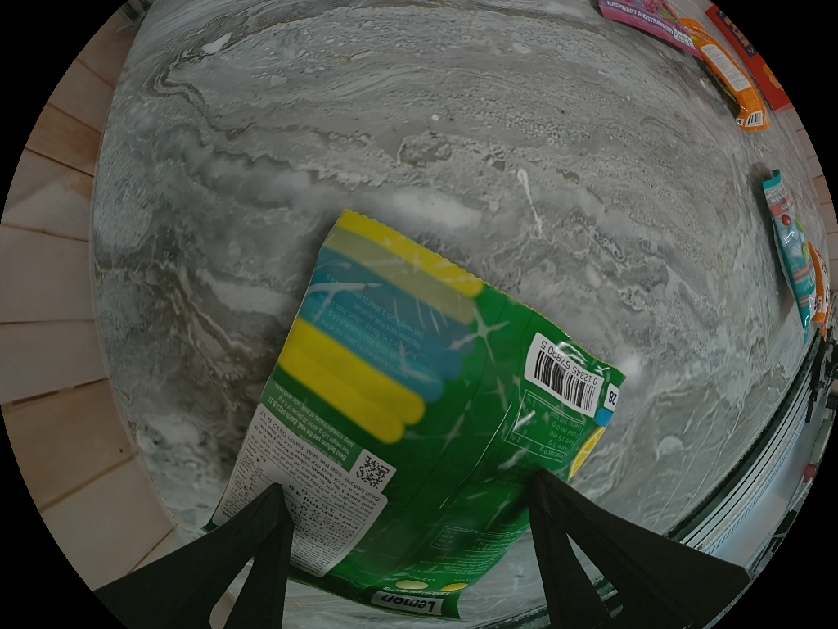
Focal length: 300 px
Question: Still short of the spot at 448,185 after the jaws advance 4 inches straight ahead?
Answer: no

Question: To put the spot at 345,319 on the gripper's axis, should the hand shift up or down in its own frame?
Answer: In the gripper frame, the vertical direction toward the spot at 345,319 is up.

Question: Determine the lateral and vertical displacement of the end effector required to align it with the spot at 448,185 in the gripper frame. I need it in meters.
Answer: It's 0.017 meters right and 0.098 meters up in the gripper's frame.

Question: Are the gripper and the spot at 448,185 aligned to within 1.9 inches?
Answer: no

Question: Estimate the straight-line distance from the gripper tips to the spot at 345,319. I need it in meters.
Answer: Close to 0.062 meters.

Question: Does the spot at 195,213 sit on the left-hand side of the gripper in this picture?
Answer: yes

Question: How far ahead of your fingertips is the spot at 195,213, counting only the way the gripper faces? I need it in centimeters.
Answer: 5.0 centimeters ahead.

